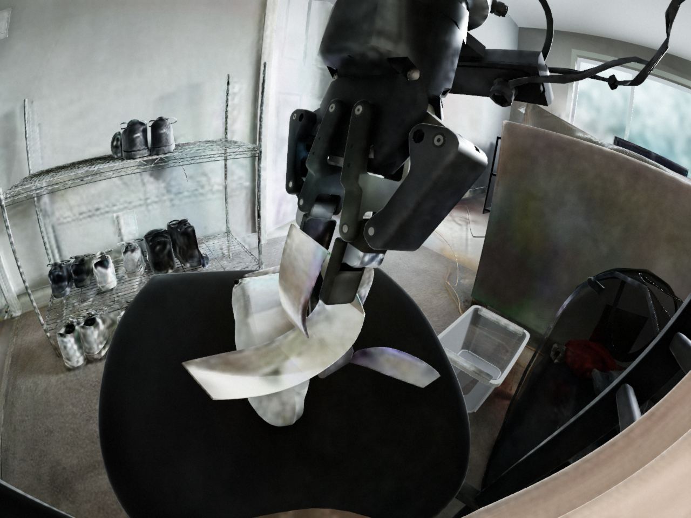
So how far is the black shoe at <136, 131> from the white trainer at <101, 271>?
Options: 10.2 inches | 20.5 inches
20.5 inches

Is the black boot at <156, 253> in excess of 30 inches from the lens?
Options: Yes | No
Yes

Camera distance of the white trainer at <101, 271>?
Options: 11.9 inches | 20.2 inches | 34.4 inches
34.4 inches

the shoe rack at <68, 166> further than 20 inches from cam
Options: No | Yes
Yes

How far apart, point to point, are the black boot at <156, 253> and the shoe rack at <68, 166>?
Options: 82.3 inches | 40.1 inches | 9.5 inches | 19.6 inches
19.6 inches

